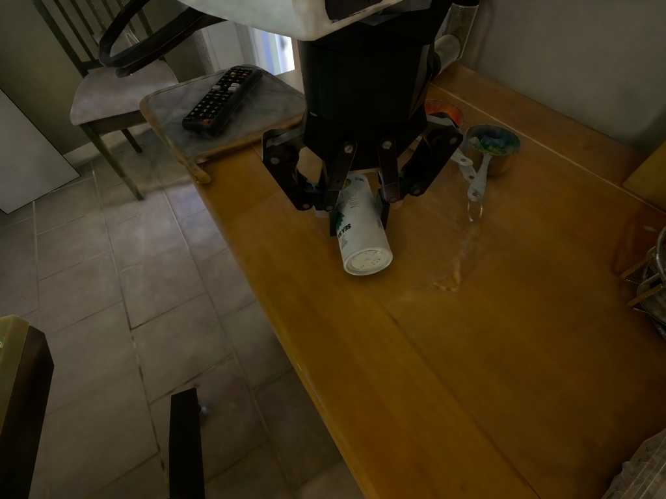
The black remote control seen at [242, 83] and the chair seen at [96, 99] are 1259 mm apart.
In this image, the depth of the chair seen at [96, 99] is roughly 1241 mm.
Relative to the measuring cup seen at [488, 167], the black remote control seen at [242, 83] is further back by 86 mm.
Between point [449, 179] and the measuring cup seen at [488, 167], the distance is 43 mm.
The vector from point [582, 398] to point [171, 131] has a length of 503 mm.
Point [95, 479] appears at a camera distance of 893 mm.
By my estimate, point [582, 398] is 207 mm from the camera.
